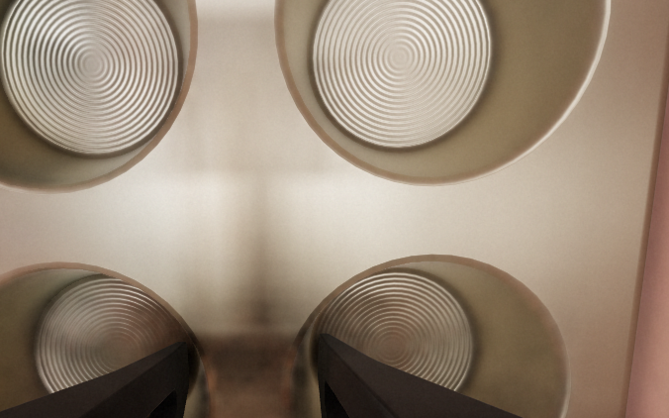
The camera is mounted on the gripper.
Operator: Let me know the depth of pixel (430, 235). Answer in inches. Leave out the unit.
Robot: 3.6
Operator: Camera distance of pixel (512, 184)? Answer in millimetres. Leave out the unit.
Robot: 92
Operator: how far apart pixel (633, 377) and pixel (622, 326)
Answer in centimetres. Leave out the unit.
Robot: 1.7
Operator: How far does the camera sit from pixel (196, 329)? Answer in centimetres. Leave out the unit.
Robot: 8.4
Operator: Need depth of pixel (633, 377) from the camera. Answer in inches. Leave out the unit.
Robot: 4.1
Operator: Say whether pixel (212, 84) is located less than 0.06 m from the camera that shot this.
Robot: no
